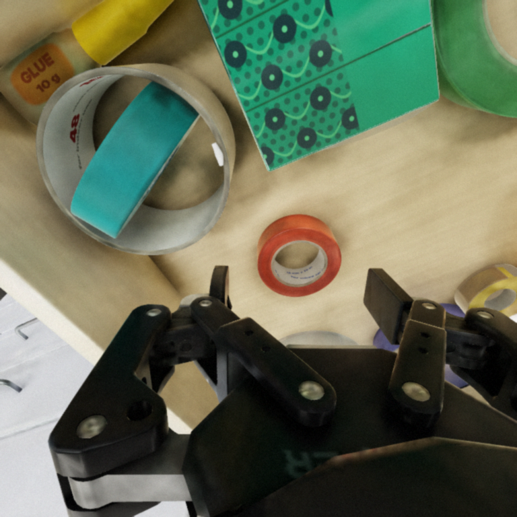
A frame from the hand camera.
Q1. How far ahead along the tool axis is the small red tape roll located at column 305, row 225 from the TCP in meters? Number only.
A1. 0.022

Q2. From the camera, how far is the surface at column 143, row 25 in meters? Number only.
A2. 0.136

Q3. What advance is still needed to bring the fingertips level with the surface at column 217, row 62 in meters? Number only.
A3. 0.024

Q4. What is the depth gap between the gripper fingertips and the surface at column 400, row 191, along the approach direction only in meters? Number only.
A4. 0.034

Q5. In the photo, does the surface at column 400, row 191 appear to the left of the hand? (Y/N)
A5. N.

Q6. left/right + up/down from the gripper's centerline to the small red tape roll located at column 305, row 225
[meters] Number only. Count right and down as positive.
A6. [0.007, -0.024]

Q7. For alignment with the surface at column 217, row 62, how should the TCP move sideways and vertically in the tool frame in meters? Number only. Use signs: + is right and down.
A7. [-0.041, -0.107]

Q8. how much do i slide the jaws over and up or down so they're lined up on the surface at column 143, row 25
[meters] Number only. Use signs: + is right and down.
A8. [-0.071, -0.118]

